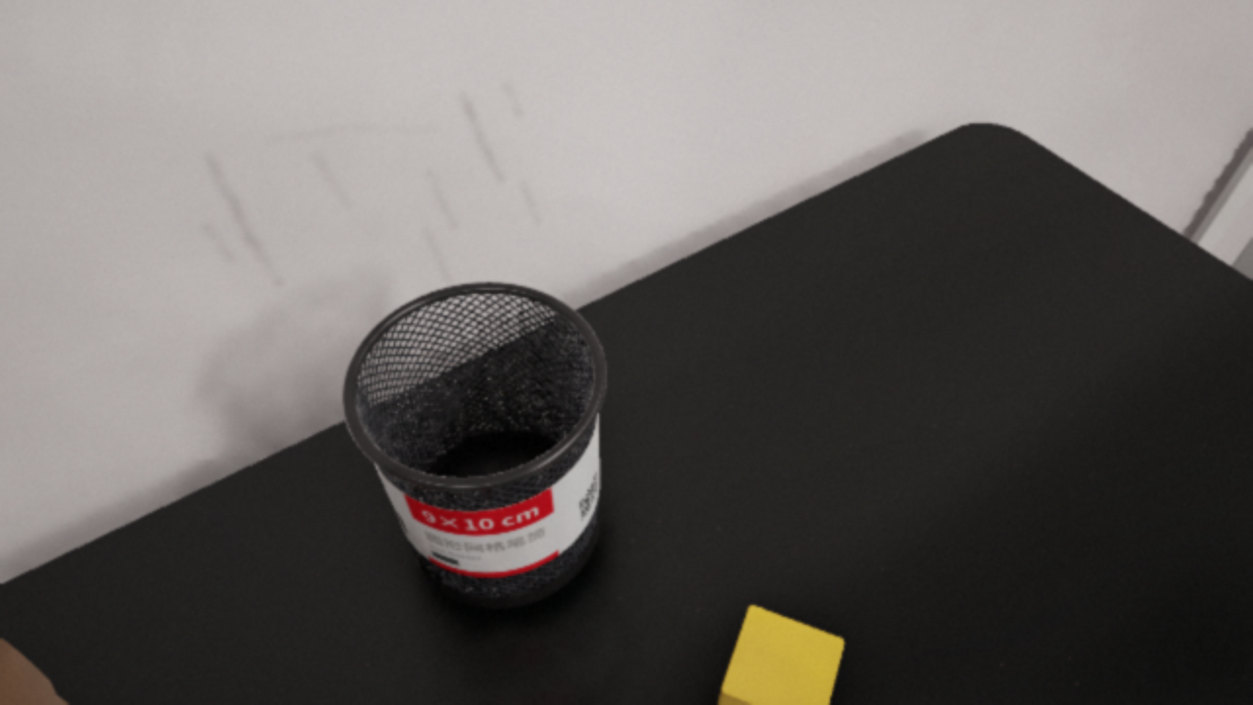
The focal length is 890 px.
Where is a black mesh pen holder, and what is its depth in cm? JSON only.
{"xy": [541, 527], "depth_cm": 31.5}
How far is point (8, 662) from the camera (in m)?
0.230
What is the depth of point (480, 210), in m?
0.420
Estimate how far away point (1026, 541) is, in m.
0.375
